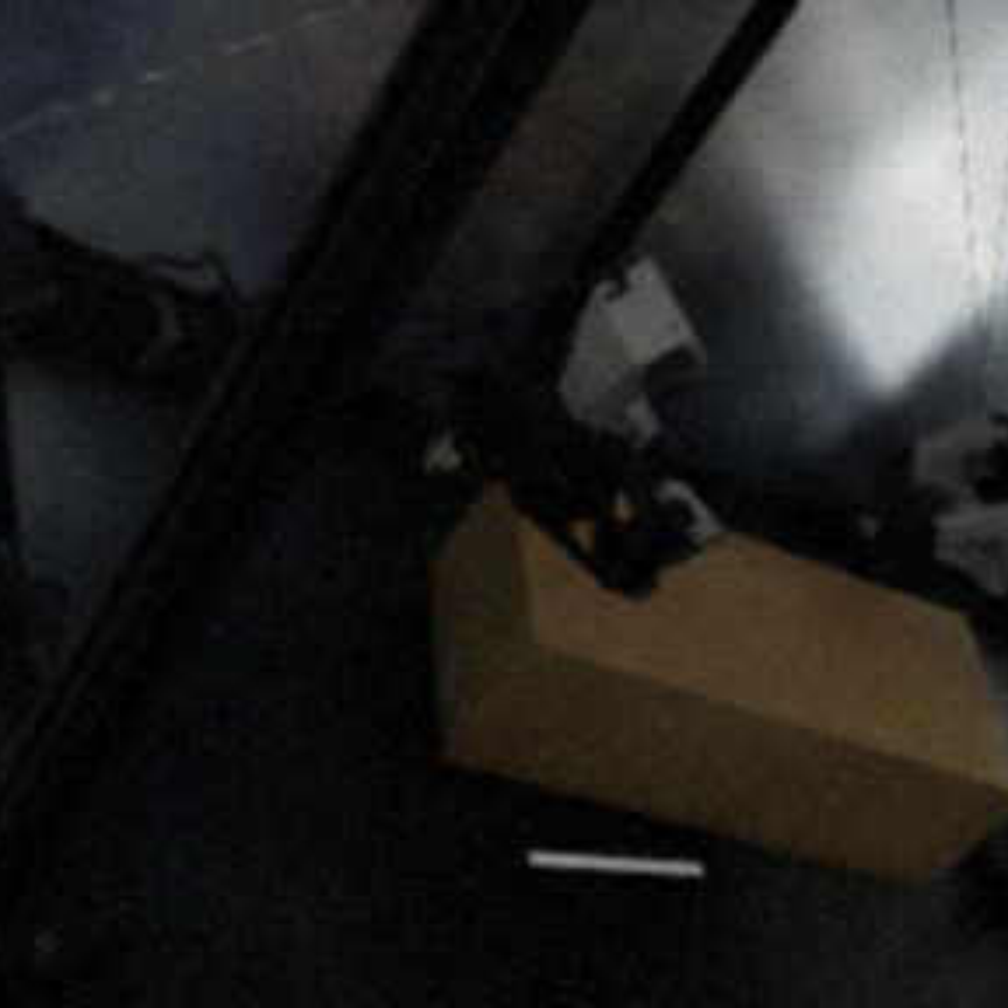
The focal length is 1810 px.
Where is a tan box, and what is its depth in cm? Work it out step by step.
Location: (845, 722)
Edges: (691, 825), (765, 542)
Span in pixels = √((765 - 691)² + (825 - 542)²) = 293 px
Actual span ≈ 22.3 cm
Depth = focal length × actual span / span in pixels = 1810 × 22.3 / 293 = 137.8 cm
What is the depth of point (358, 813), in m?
1.155
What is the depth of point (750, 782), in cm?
129.0
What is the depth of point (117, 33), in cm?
117.1
